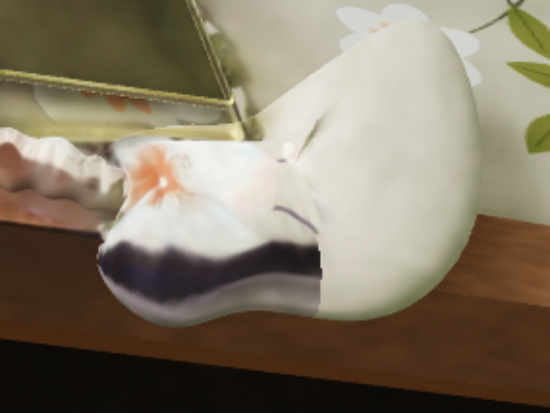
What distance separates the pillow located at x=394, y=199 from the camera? 1.35 m.
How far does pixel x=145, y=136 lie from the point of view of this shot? 1.38 m.
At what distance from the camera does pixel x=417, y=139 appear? 1.38 m.
